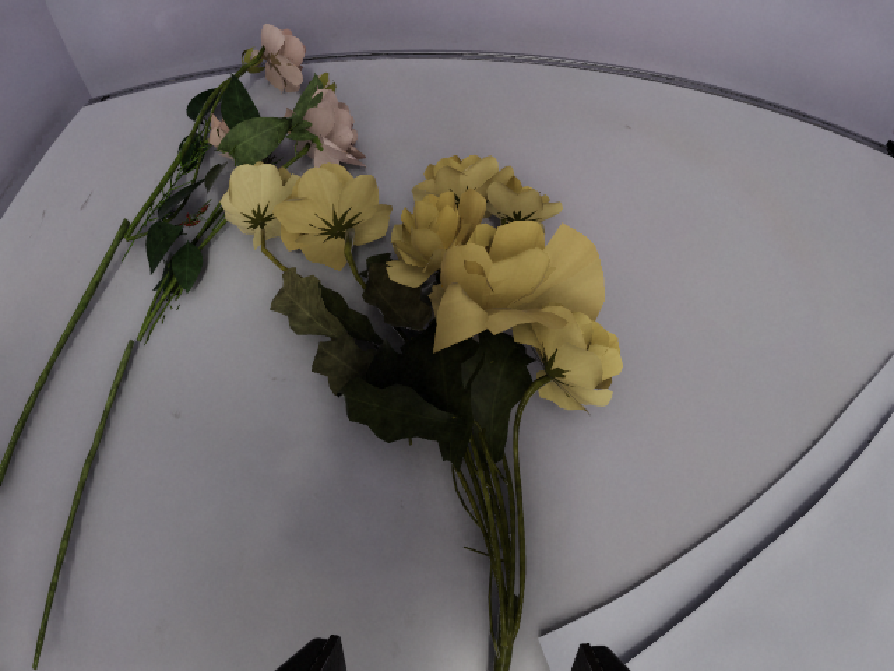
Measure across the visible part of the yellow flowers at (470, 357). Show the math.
Real span ≈ 12.6 cm
Edges: (363, 424), (603, 276)
Span in the image = √((603 - 363)² + (424 - 276)²) = 282 px
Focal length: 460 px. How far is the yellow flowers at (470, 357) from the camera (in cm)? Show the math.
Distance = focal length × real span / span in the image = 460 × 12.6 / 282 = 20.6 cm
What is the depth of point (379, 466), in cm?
21.5
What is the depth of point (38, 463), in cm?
20.4
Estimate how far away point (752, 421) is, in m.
0.22
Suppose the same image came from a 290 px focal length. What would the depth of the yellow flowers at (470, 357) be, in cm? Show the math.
Distance = focal length × real span / span in the image = 290 × 12.6 / 282 = 13.0 cm
